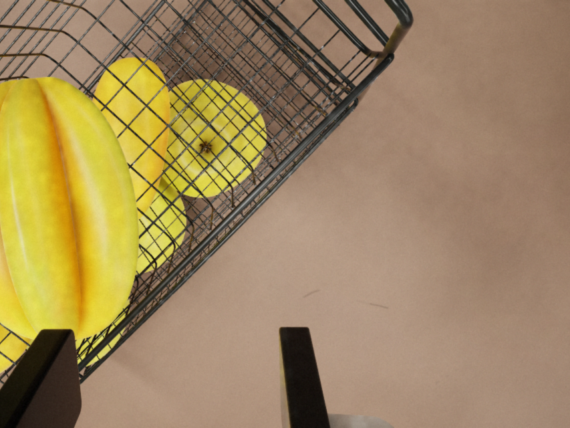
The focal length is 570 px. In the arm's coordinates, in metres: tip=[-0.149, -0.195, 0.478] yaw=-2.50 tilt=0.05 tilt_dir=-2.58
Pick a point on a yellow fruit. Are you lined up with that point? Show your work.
Yellow fruit: pixel (29, 215)
Going straight down, the gripper lands at: (209, 128)
Gap right in the image ≈ -0.053 m
Gap up in the image ≈ 0.016 m (as if seen from straight overhead; perspective puts the point's pixel below the landing spot)
Image right, in the arm's axes = (cos(yaw), sin(yaw)) = (cos(-2.50), sin(-2.50)) = (-0.801, -0.598)
Image up, in the arm's axes = (-sin(yaw), cos(yaw)) = (0.598, -0.801)
Move = gap right × image right + gap up × image up = -0.053 × (-0.801, -0.598) + 0.016 × (0.598, -0.801) = (0.052, 0.019) m
New position = tip + move = (-0.149, -0.195) + (0.052, 0.019) = (-0.097, -0.176) m
Distance to move = √(0.052² + 0.019²) = 0.055 m
Lined up (within 0.02 m)? 0.055 ≥ 0.02, so no
